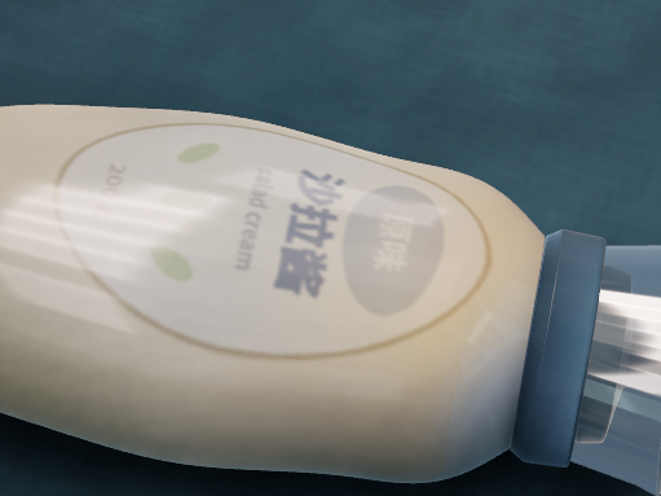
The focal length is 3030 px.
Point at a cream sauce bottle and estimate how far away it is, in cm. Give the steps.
Position in the image: (373, 350)
Opposite edges: (342, 476), (369, 151)
Apparent span = sqrt((369 - 342)^2 + (476 - 151)^2) = 326 px
Physical span ≈ 6.0 cm
Depth = focal length * physical span / apparent span = 3030 * 6.0 / 326 = 55.8 cm
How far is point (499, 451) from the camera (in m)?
0.559
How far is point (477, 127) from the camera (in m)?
0.630
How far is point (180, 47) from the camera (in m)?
0.638
